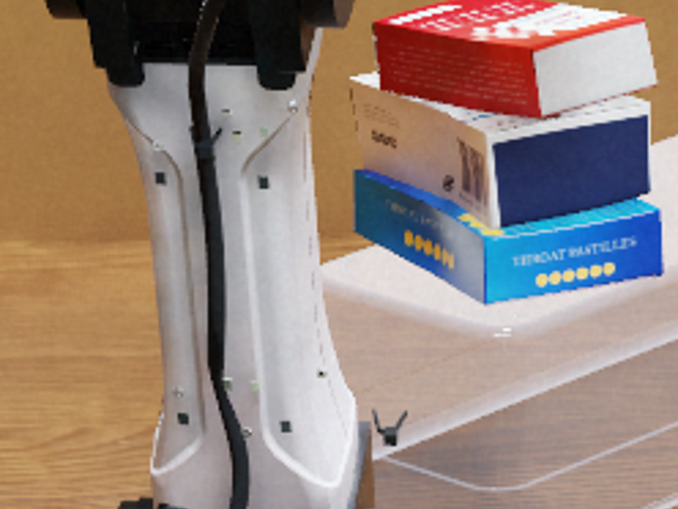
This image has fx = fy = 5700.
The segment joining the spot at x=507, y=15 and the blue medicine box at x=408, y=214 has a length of 0.09 m.
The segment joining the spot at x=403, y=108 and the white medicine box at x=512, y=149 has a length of 0.07 m.
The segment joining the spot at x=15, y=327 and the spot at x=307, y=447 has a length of 0.71 m.
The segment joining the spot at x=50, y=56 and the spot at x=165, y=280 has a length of 0.83 m.
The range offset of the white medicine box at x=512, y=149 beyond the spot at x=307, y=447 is 0.41 m.
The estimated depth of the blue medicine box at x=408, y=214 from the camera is 2.31 m.
